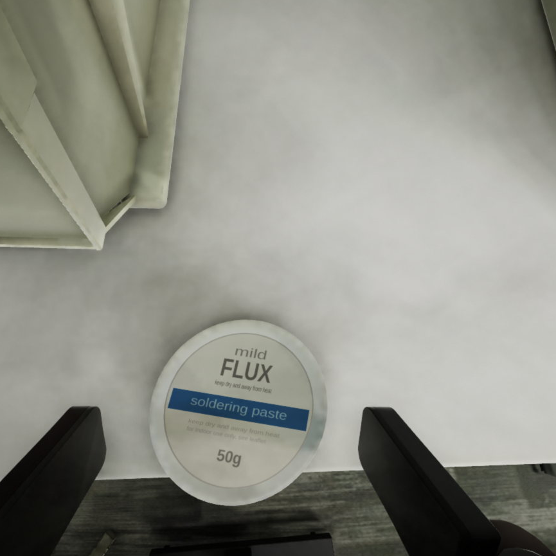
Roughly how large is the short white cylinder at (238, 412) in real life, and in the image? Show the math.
Actual size ≈ 5.9 cm
Edge pixels: (171, 479), (305, 346)
Size in the image = sqrt((305 - 171)^2 + (479 - 346)^2) = 189 px
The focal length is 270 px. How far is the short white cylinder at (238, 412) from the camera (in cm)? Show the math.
Depth = focal length * actual size / size in the image = 270 * 5.9 / 189 = 8.4 cm
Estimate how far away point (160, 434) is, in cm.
8.4
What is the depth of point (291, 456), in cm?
8.2
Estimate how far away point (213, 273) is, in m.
0.130
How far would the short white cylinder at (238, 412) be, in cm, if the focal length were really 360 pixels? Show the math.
Depth = focal length * actual size / size in the image = 360 * 5.9 / 189 = 11.2 cm
